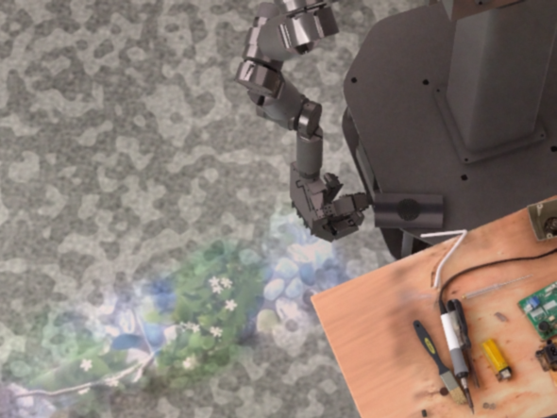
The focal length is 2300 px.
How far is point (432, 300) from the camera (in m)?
4.063
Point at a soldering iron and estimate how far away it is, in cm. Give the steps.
Position in the image: (455, 350)
Edges: (438, 301), (473, 408)
Apparent size = sqrt((473 - 438)^2 + (408 - 301)^2) = 113 px
Real size: about 20.7 cm
Depth = focal length * real size / apparent size = 2300 * 20.7 / 113 = 421.3 cm
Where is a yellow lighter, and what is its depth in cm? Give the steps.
Position in the image: (490, 349)
Edges: (487, 340), (508, 377)
Apparent size = sqrt((508 - 487)^2 + (377 - 340)^2) = 43 px
Real size: about 7.7 cm
Depth = focal length * real size / apparent size = 2300 * 7.7 / 43 = 411.9 cm
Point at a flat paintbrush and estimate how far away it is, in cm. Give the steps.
Position in the image: (447, 376)
Edges: (414, 320), (462, 403)
Apparent size = sqrt((462 - 414)^2 + (403 - 320)^2) = 96 px
Real size: about 17.0 cm
Depth = focal length * real size / apparent size = 2300 * 17.0 / 96 = 407.3 cm
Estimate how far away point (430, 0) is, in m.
3.806
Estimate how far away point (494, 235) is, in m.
4.103
